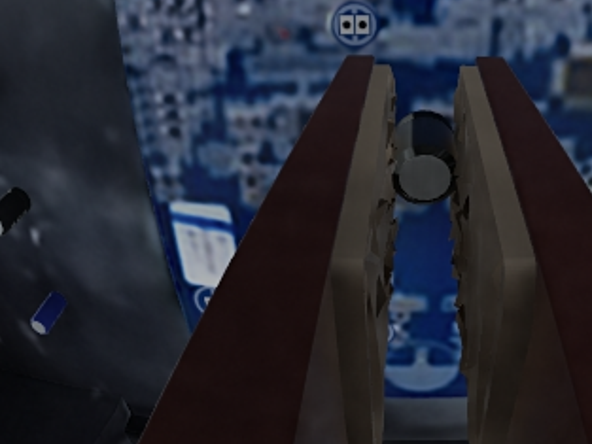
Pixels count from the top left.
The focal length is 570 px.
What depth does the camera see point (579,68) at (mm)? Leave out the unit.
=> 78
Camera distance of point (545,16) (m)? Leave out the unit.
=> 0.07
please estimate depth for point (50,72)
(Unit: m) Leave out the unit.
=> 0.10
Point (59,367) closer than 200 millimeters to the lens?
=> Yes
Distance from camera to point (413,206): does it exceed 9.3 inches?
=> No
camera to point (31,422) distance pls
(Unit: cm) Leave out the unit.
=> 14
